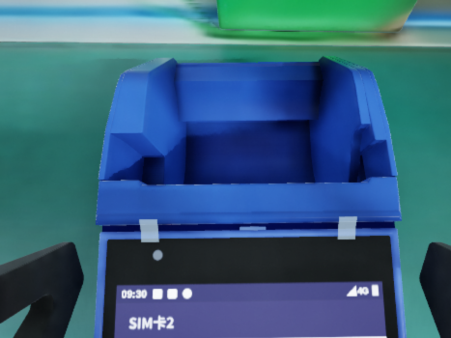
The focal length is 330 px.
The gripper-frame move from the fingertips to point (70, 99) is 8.8 centimetres left, 2.7 centimetres up and 8.8 centimetres forward.
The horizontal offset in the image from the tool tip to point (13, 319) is 9.3 centimetres left.
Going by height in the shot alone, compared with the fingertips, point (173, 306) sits lower.
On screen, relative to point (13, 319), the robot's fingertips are higher.
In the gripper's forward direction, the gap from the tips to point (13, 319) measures 1.6 centimetres.
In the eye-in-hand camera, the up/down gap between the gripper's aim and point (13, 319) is 4.2 centimetres down.
